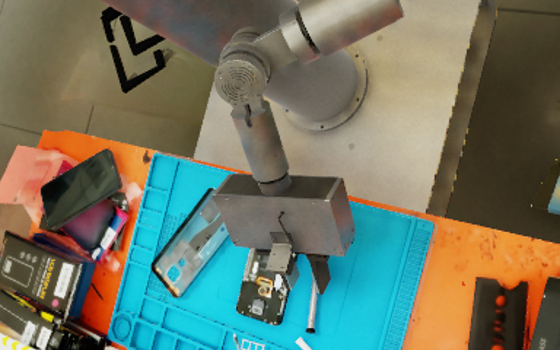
The actual distance between the screen box located at (25, 260) and the point at (238, 260) is close to 365 mm.
The actual distance between the point at (127, 317) and the blue silicone repair mat located at (378, 325) is close to 413 mm.
The actual distance between the pink sheet located at (19, 190) and the point at (429, 91) is close to 762 mm.
The actual distance between the point at (248, 91) and the point at (341, 78) is close to 483 mm.
The actual distance between the point at (197, 283) and the point at (168, 213) is close to 122 mm.
The point at (168, 213) sits 895 mm from the camera.
